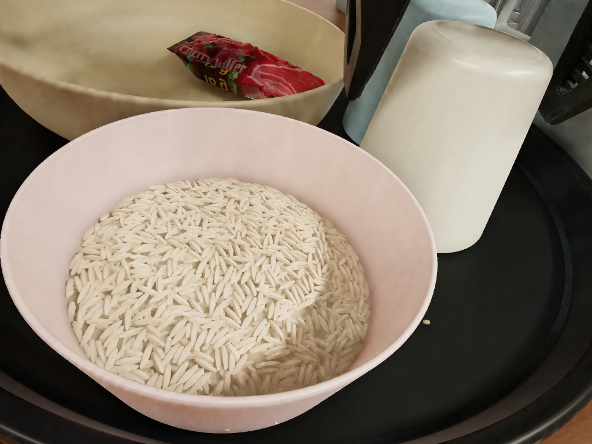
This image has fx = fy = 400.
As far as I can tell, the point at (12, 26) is 22.8cm from the camera.
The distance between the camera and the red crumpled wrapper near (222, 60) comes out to 26.6cm.
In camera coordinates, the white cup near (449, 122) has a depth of 15.6cm.
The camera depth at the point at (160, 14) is 30.5cm.
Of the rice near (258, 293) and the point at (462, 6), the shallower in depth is the rice near (258, 293).
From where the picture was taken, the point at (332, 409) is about 12.8cm away.
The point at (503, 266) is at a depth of 19.2cm.
